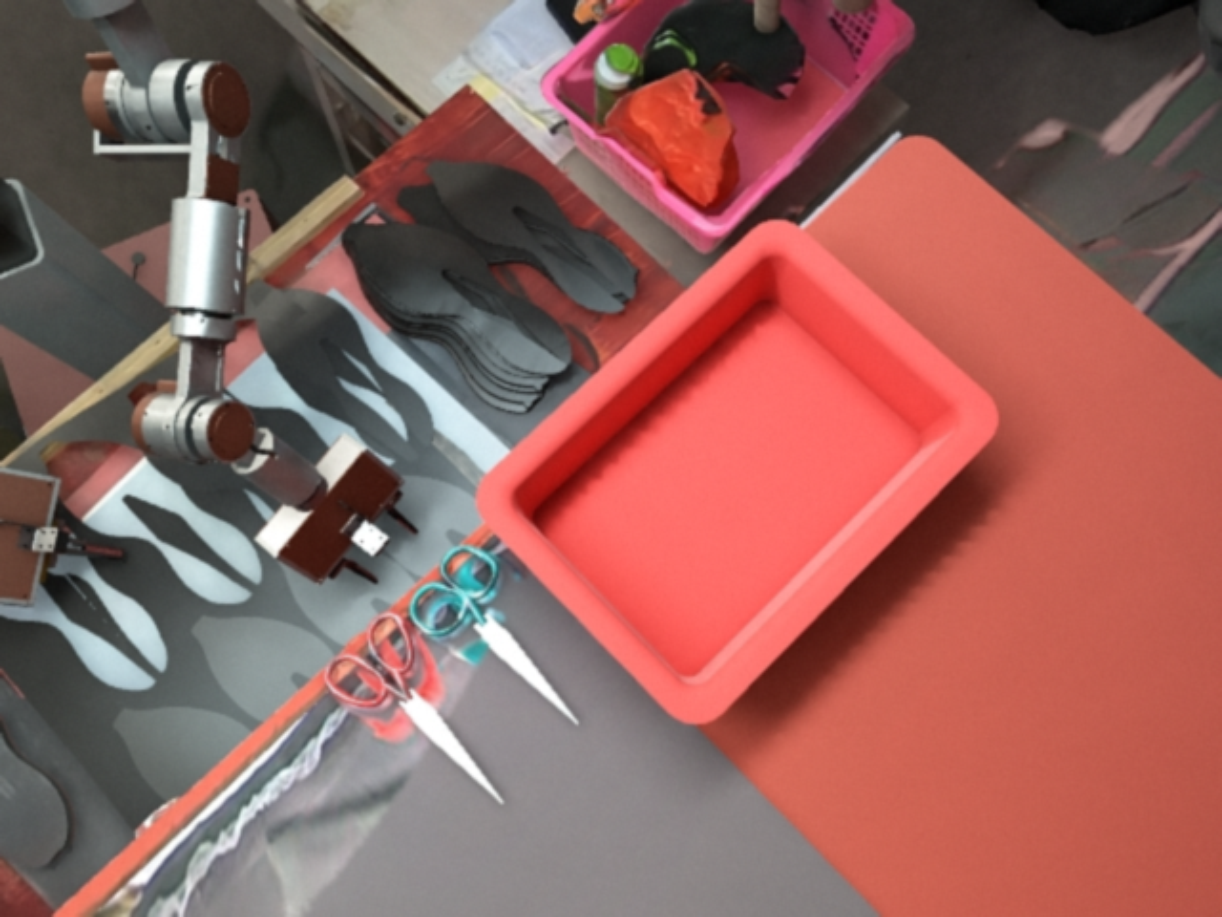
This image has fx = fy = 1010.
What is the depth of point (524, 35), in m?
1.695
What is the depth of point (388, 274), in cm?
133.1
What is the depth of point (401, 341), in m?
1.356
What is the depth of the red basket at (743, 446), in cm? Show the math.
Real size ≈ 36.5 cm
Edges: (578, 618), (889, 307)
Size in the image = √((889 - 578)² + (618 - 307)²) = 440 px
Distance from the camera = focal length × real size / size in the image = 1010 × 36.5 / 440 = 83.8 cm
